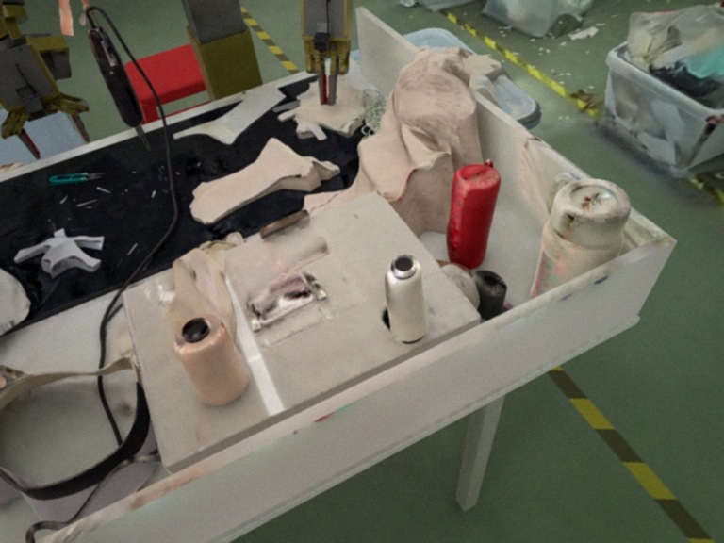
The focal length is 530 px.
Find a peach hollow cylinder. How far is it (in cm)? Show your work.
Position in the image: (196, 337)
Endpoints: (186, 371), (235, 346)
Apparent span = sqrt((235 - 186)^2 + (371 - 346)^2) = 55 px
Real span: about 5.6 cm
Distance = focal length * real span / apparent span = 530 * 5.6 / 55 = 54.0 cm
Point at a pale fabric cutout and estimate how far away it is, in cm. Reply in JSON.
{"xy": [243, 116], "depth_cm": 116.2}
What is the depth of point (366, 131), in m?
1.095
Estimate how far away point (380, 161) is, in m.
0.910
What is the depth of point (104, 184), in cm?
105.0
